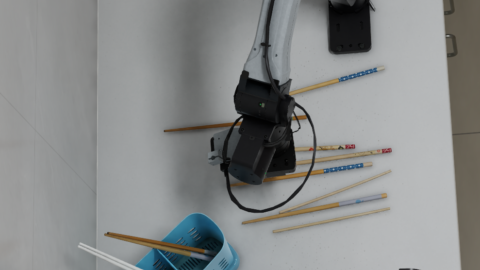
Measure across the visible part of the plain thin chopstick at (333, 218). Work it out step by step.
Physical size ≈ 19.7 cm
Endpoints: (272, 231), (390, 208)
Apparent size = √((390 − 272)² + (231 − 208)²) = 120 px
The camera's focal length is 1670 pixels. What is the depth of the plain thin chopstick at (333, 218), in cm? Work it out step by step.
Distance from the camera = focal length × physical size ÷ apparent size = 1670 × 19.7 ÷ 120 = 274.2 cm
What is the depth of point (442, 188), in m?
2.738
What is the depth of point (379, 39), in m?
2.837
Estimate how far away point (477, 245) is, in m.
3.533
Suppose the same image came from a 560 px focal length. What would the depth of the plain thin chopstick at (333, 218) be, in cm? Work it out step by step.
Distance from the camera = focal length × physical size ÷ apparent size = 560 × 19.7 ÷ 120 = 91.9 cm
